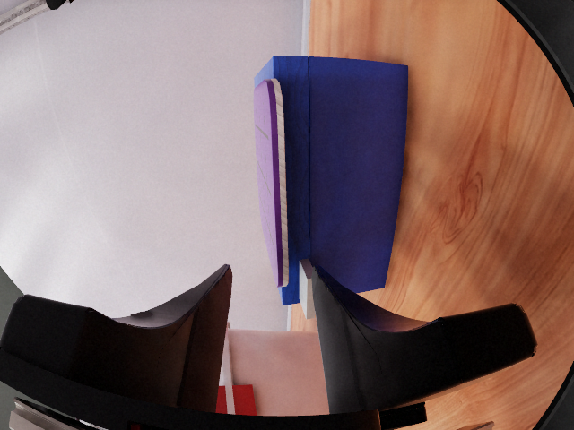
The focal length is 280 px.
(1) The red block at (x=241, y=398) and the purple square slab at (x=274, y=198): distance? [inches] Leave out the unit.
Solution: 10
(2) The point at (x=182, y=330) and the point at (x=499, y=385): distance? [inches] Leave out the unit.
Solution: 6
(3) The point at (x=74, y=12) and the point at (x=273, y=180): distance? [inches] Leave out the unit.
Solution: 18
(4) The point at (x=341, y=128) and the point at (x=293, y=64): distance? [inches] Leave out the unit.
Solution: 2
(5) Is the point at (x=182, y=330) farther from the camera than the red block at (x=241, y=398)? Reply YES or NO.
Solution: NO
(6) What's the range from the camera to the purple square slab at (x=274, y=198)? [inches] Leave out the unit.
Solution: 5
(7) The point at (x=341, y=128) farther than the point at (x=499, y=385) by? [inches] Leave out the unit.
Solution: 3
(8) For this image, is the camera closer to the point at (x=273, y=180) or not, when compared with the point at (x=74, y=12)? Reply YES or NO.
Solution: YES
